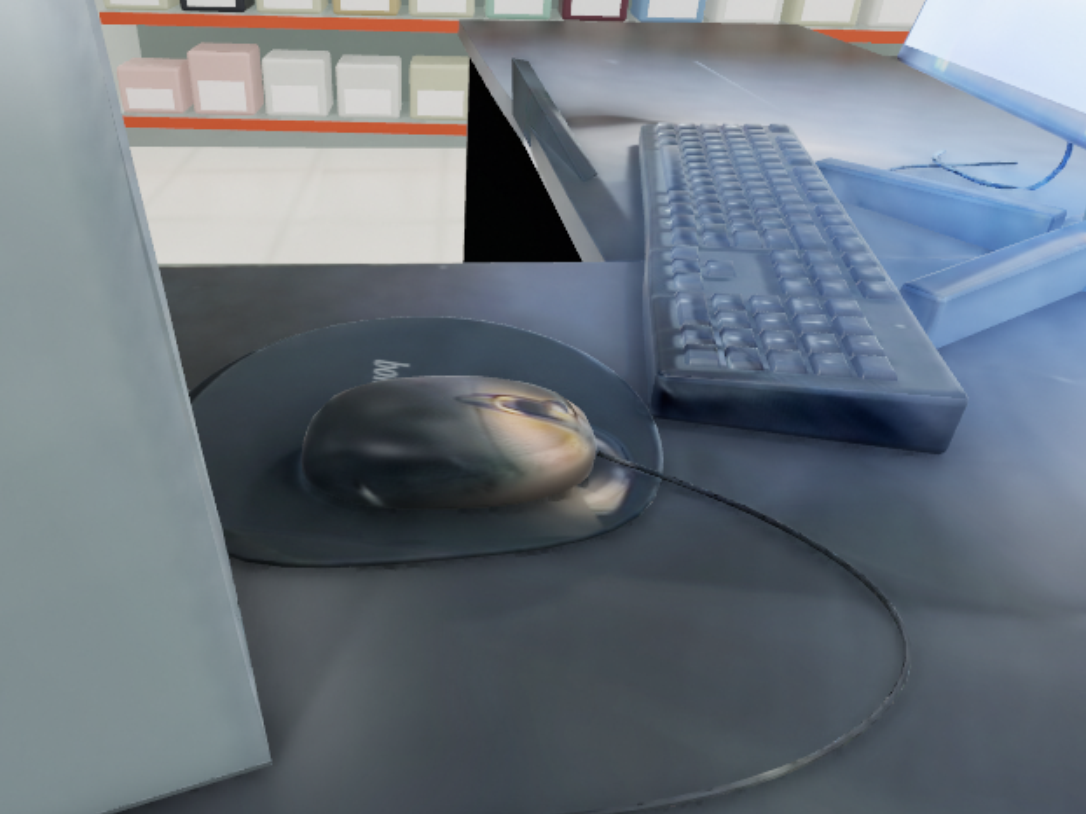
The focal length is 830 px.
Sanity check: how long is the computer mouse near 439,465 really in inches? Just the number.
4.4
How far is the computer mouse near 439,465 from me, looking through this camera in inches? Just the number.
11.7
